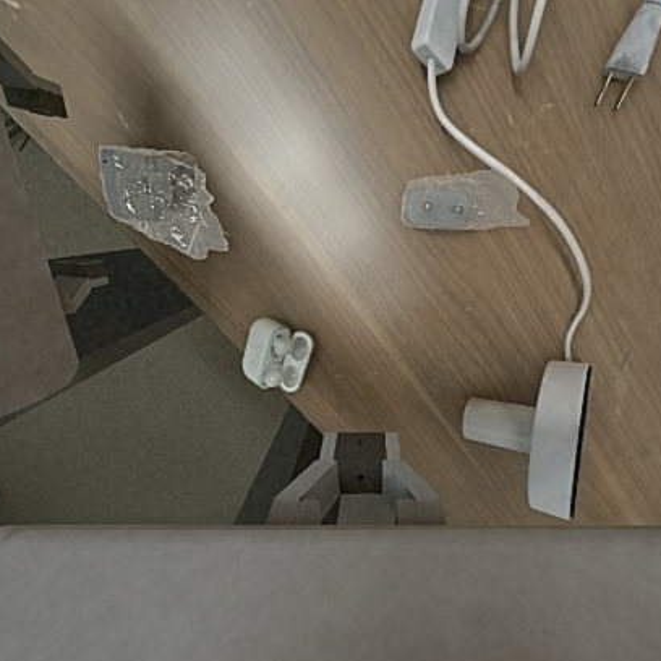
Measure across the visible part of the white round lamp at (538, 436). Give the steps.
Actual span ≈ 9.8 cm
Endpoints: (461, 427), (582, 442)
Span in pixels = √((582 - 461)² + (442 - 427)²) = 122 px
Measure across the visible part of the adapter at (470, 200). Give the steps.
Actual span ≈ 7.3 cm
Endpoints: (401, 206), (520, 196)
Span in pixels = √((520 - 401)² + (206 - 196)²) = 119 px
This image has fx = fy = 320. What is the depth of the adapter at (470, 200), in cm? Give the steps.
Depth = focal length × actual span / span in pixels = 320 × 7.3 / 119 = 19.6 cm
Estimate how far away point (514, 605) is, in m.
0.064
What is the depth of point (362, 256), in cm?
25.5
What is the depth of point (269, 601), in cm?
6.5
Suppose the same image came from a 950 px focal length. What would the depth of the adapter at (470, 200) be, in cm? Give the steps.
Depth = focal length × actual span / span in pixels = 950 × 7.3 / 119 = 58.3 cm
